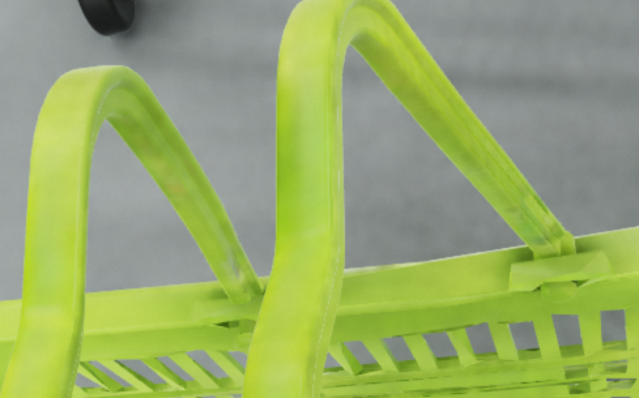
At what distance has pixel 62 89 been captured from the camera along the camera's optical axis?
159mm

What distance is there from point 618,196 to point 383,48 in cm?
31.2

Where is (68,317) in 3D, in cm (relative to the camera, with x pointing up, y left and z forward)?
(-1.6, 3.5, 13.8)

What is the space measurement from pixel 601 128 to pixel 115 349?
10.56 inches

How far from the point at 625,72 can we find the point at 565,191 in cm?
6.5

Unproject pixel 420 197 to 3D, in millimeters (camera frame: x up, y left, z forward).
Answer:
(0, -48, 485)

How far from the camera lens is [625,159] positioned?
18.32 inches

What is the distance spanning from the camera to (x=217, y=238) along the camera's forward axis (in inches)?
9.28

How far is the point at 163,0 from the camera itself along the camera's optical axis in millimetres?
576

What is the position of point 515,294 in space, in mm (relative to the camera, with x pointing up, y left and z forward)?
(-25, -51, 263)

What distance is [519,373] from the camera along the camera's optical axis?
313 millimetres

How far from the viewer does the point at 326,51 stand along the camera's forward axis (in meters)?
0.144

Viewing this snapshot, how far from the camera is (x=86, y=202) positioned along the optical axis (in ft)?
0.482

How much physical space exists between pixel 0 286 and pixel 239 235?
136 mm

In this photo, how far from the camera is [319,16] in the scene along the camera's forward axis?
0.149 meters

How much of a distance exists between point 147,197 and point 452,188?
0.159 m

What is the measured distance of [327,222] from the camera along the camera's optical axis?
5.26 inches
